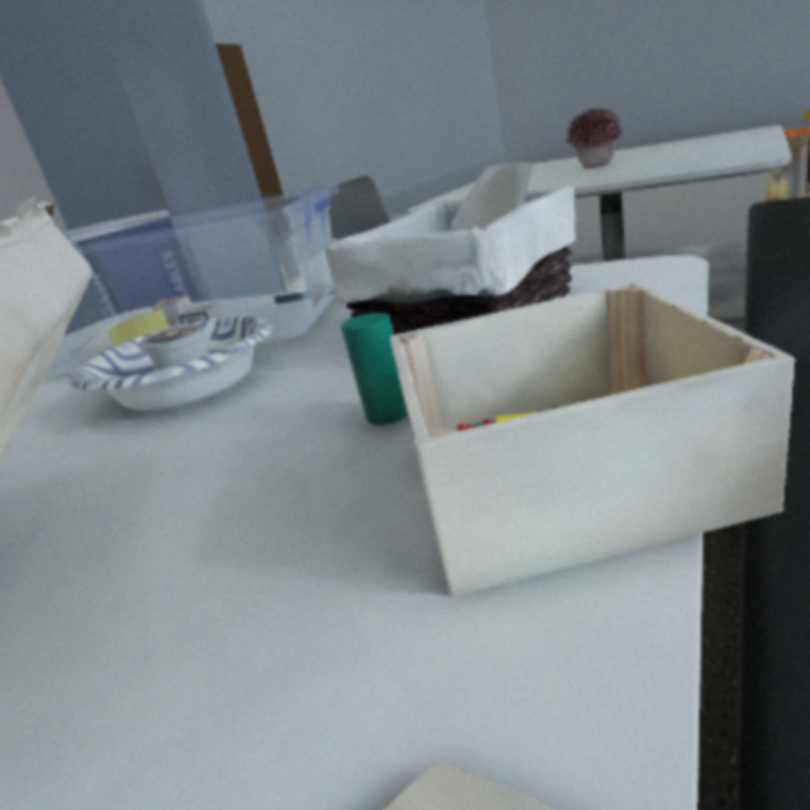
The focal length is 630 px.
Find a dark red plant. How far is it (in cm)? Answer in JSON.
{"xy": [597, 147], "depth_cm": 144.6}
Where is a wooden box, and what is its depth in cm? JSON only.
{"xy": [626, 367], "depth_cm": 33.5}
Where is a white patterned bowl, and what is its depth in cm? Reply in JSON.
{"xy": [185, 383], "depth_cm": 45.0}
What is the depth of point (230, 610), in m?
0.24
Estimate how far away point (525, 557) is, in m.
0.23
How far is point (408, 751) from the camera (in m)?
0.17
